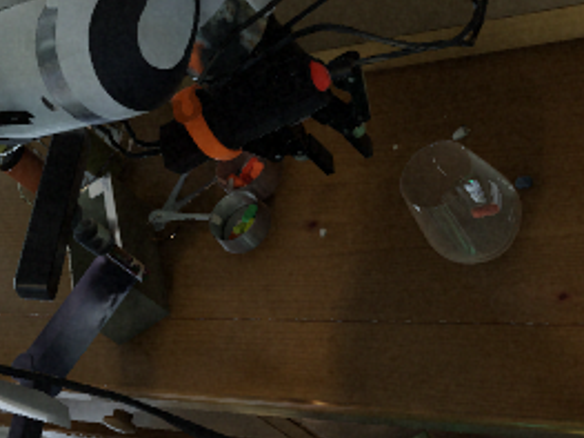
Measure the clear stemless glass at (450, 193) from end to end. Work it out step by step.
True size ≈ 11.2 cm
Edges: (413, 155), (505, 248)
Apparent size = sqrt((505 - 413)^2 + (248 - 155)^2) = 131 px
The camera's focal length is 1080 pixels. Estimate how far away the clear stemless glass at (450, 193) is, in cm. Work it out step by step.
Distance = focal length * true size / apparent size = 1080 * 11.2 / 131 = 92.3 cm
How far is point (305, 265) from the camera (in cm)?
109.8
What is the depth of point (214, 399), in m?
1.070
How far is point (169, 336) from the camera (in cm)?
115.0
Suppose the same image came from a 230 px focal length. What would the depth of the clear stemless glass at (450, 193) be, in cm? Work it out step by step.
Distance = focal length * true size / apparent size = 230 * 11.2 / 131 = 19.7 cm
